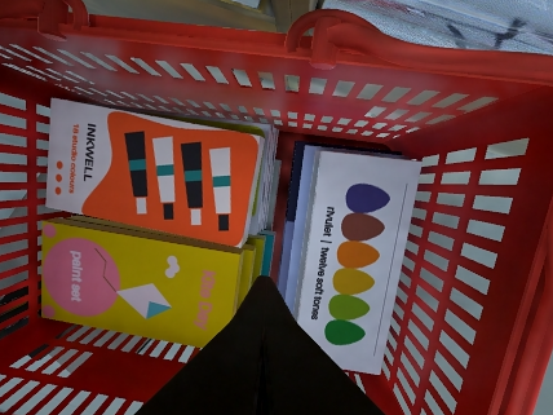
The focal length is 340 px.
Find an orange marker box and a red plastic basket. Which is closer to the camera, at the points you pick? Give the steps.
Orange marker box: at (193, 159), depth: about 33.4 cm
Red plastic basket: at (530, 313), depth: about 19.8 cm
Depths: 19.8 < 33.4
Closer: red plastic basket
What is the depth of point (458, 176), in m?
0.884
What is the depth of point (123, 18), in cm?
19.5
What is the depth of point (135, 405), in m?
1.134
